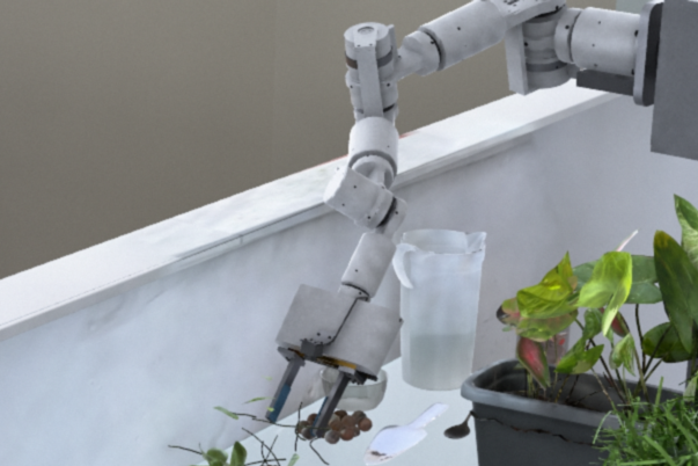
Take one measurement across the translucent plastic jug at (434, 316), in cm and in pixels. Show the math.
Real size ≈ 25.3 cm
Endpoints: (430, 390), (440, 229)
Size in pixels = √((440 - 430)² + (390 - 229)²) = 161 px
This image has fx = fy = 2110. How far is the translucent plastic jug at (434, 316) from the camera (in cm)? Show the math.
Depth = focal length · real size / size in pixels = 2110 · 25.3 / 161 = 331.6 cm
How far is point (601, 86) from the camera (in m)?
3.21
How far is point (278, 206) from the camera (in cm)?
303.1
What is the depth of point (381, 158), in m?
2.97
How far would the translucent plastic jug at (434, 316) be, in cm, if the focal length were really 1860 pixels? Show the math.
Depth = focal length · real size / size in pixels = 1860 · 25.3 / 161 = 292.3 cm
